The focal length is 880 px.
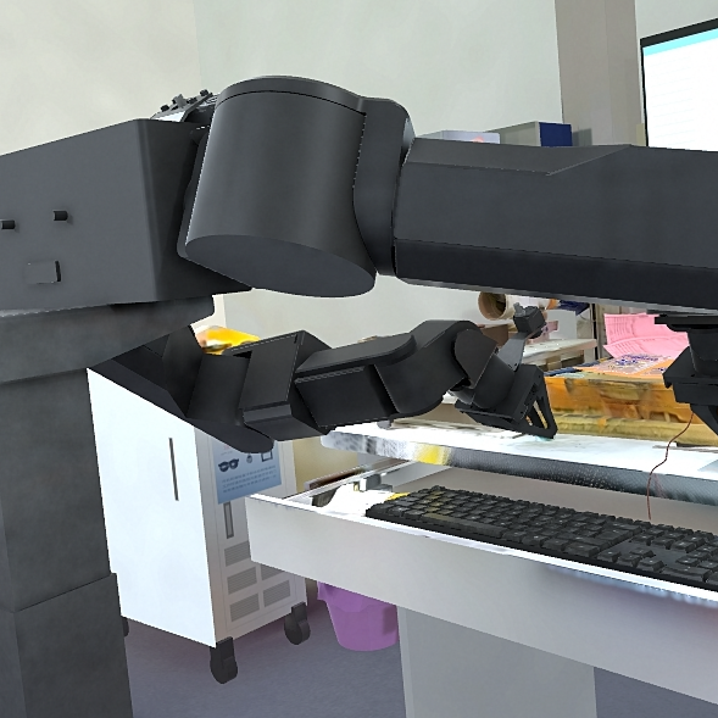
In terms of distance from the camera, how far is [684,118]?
3.864 ft

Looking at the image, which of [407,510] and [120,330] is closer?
[120,330]

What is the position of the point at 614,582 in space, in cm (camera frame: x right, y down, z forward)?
(20.0, 17.4, 68.0)

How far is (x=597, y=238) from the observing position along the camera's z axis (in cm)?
47.5

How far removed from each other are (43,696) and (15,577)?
0.267ft

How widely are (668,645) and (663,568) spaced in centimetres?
7.6

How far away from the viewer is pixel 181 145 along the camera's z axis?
579 millimetres

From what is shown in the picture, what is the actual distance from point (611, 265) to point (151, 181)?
0.955 feet

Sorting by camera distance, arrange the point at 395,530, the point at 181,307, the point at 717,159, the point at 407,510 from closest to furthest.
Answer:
the point at 717,159, the point at 181,307, the point at 395,530, the point at 407,510

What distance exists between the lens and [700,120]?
3.811ft

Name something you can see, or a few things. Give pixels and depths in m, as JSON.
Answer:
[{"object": "yellow rectangular block", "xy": [605, 429], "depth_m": 0.991}]

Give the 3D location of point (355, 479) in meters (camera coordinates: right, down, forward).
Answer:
(-0.005, 0.157, 1.142)

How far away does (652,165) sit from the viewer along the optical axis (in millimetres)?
469

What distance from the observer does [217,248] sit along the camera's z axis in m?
0.530

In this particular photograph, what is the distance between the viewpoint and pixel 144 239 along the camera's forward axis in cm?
56.8

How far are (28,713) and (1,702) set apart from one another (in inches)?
1.18

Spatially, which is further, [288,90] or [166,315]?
[166,315]

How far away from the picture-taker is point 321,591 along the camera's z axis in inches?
87.72
